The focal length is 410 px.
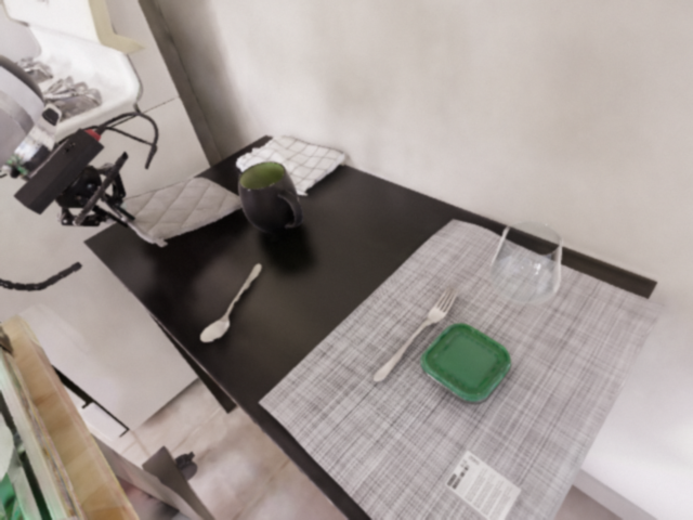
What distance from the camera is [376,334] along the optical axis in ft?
1.910

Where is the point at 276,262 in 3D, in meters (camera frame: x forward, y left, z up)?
(0.722, 0.123, -0.005)

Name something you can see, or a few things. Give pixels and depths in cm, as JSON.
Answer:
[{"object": "black mug", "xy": [262, 207], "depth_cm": 71.4}, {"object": "glass cup", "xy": [532, 241], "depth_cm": 56.9}, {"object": "fork", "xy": [435, 317], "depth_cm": 58.4}, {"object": "silver utensil", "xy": [220, 325], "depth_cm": 63.5}, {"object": "grey pot holder", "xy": [188, 197], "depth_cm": 85.3}]

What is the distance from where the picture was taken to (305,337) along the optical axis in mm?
598

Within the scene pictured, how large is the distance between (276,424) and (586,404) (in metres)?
0.366

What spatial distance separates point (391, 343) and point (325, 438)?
0.153m

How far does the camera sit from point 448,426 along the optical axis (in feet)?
1.563

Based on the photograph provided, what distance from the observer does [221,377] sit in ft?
1.872

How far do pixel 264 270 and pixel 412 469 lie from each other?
400mm

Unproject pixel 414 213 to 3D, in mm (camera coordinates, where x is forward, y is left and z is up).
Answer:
(761, -126, 85)

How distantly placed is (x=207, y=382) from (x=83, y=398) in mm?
333

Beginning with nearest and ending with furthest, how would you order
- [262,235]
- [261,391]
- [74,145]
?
1. [261,391]
2. [74,145]
3. [262,235]

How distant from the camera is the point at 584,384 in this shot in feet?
1.601

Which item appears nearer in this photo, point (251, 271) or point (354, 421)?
point (354, 421)

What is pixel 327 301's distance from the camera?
640 mm

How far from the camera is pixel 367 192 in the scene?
83.1cm

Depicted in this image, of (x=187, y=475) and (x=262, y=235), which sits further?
(x=187, y=475)

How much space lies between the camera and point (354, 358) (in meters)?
0.559
